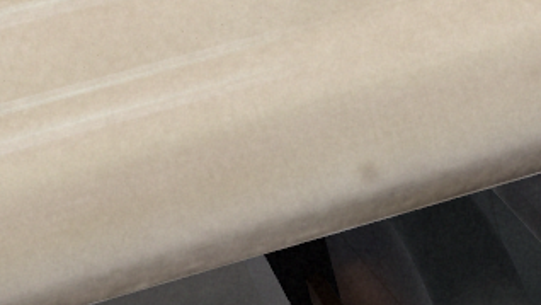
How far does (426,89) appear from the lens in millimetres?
131

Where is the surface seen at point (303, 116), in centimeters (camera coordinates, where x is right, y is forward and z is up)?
(0.4, 13.0, 0.5)

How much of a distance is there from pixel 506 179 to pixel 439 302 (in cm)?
20.5

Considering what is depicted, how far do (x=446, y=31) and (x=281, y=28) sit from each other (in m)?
0.02

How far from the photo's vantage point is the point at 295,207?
0.433ft

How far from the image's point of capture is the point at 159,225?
0.13m

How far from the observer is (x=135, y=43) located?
0.432 ft

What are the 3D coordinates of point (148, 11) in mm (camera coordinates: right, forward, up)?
(-15, 131, 18)

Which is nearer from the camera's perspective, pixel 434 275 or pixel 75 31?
pixel 75 31

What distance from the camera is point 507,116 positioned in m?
0.13

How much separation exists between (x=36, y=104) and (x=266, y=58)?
2.9 cm

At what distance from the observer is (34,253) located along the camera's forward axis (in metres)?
0.13

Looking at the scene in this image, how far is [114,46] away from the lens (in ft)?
0.43

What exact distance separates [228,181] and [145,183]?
10 mm

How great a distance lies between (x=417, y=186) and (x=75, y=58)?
47mm

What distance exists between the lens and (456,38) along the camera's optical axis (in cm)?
13.0

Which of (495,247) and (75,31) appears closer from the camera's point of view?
(75,31)

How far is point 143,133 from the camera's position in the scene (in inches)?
5.02

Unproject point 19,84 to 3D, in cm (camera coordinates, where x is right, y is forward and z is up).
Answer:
(-3.2, 13.1, 0.9)
